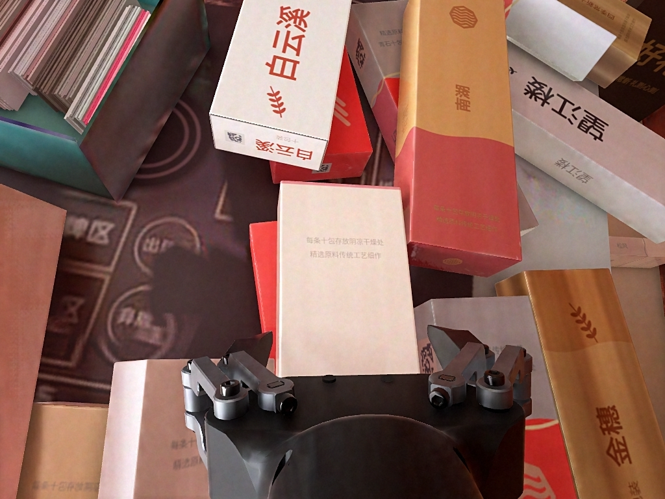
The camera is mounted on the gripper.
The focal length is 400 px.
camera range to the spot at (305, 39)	32.9 cm
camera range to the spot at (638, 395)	32.5 cm
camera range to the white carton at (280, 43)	32.3 cm
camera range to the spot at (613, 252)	90.0 cm
